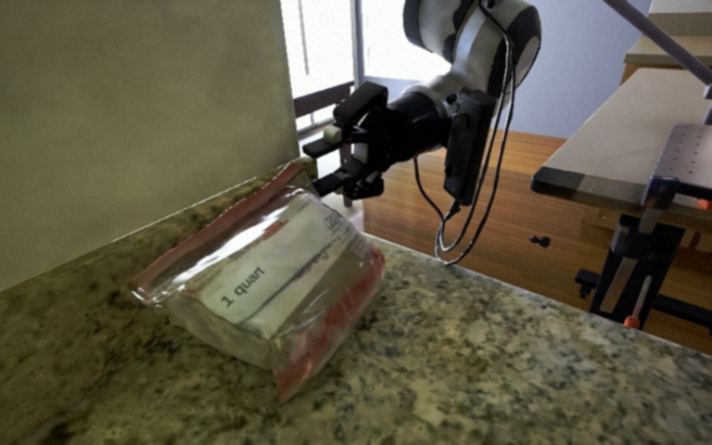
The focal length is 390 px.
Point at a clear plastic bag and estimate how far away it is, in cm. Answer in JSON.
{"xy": [286, 289], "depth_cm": 30.4}
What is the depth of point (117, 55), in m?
0.277
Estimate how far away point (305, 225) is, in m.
0.355
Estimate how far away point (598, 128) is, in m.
0.861
